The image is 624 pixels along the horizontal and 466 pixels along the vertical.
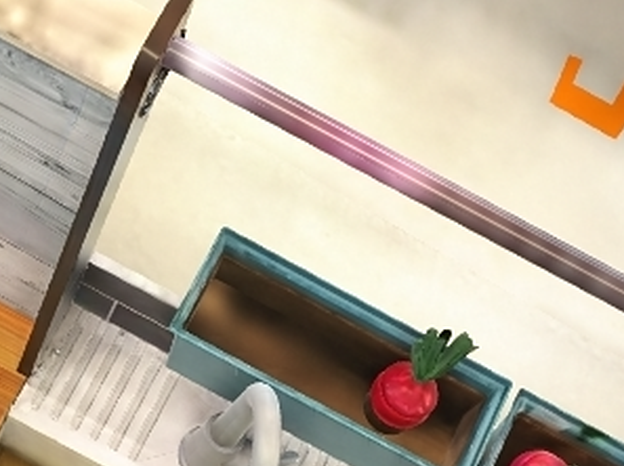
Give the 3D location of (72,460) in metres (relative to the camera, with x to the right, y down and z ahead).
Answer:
(-0.203, 0.193, 1.471)

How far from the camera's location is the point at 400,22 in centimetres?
237.8

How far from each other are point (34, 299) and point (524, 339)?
0.95 metres

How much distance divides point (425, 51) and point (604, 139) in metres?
0.27

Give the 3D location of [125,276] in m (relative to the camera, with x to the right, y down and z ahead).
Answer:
(-0.150, 0.034, 1.406)

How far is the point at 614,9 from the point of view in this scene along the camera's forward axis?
247.8cm

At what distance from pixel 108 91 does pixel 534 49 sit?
143.8 centimetres

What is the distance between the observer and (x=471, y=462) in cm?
135.6

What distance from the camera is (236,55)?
229.2 centimetres

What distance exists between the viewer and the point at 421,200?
1.05 metres

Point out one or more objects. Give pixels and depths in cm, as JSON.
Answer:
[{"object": "grey faucet", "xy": [263, 410], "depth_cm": 126.8}]

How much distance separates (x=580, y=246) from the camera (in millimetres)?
2316

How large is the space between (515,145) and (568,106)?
103 millimetres

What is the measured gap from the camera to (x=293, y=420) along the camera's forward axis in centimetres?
140.7

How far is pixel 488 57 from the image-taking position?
2392 mm
